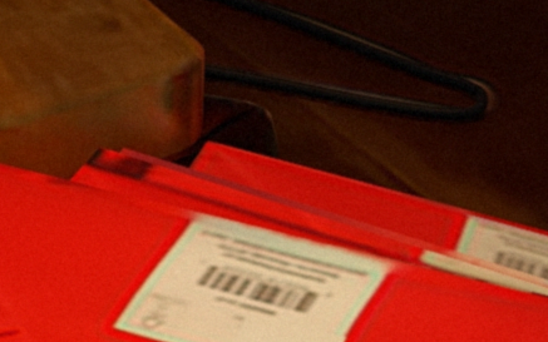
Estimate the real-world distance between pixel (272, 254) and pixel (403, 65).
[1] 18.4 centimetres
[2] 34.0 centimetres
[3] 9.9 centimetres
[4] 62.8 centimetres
4

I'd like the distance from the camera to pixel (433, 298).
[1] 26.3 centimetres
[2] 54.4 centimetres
2

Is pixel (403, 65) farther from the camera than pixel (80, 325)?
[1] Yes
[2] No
1

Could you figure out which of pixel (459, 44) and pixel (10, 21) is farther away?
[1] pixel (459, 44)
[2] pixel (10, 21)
1

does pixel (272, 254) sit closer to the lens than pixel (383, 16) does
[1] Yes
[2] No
1

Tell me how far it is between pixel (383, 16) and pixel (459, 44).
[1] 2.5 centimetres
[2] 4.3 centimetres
2

